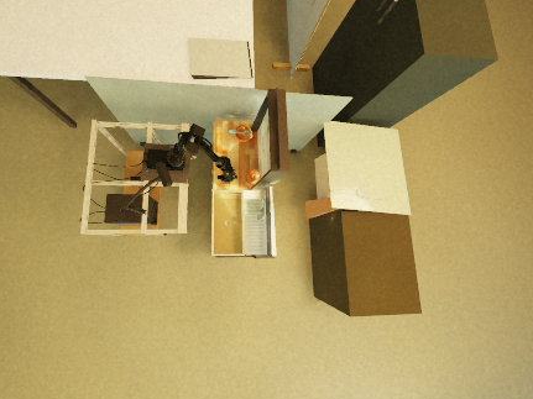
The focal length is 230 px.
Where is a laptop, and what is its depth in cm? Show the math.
Position in the image: (220, 59)
Opposite edges: (189, 58), (250, 58)
Apparent size = 250 - 189 = 61 px
Physical size: about 30.8 cm
Depth = focal length * physical size / apparent size = 230 * 30.8 / 61 = 116.1 cm
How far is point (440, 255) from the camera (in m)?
1.882
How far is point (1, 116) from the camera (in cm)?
170.3
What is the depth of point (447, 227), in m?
1.930
